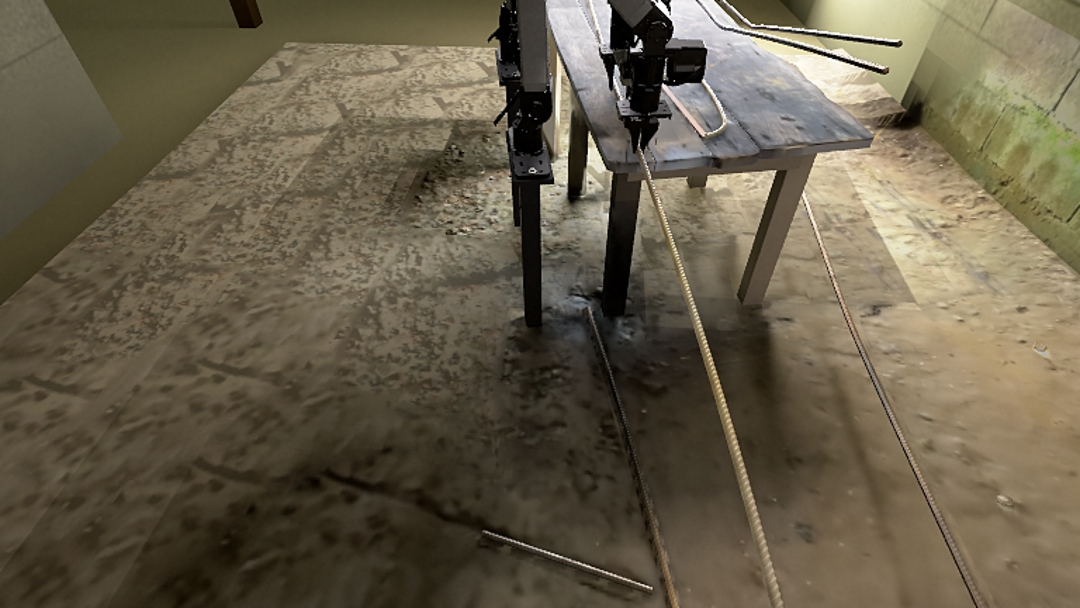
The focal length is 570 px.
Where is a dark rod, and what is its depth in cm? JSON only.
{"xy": [640, 482], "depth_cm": 122.0}
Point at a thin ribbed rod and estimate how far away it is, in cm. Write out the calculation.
Pixel: (625, 581)
Edges: (482, 532), (652, 591)
Apparent size = sqrt((652 - 482)**2 + (591 - 532)**2) = 180 px
Physical size ~ 34.2 cm
Depth = focal length * physical size / apparent size = 570 * 34.2 / 180 = 108.3 cm
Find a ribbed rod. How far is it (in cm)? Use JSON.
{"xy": [942, 524], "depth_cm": 96.3}
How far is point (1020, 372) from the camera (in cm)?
144.0
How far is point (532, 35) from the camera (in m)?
1.025
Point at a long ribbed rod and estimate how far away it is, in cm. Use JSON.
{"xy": [705, 349], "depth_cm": 81.9}
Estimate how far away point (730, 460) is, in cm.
126.7
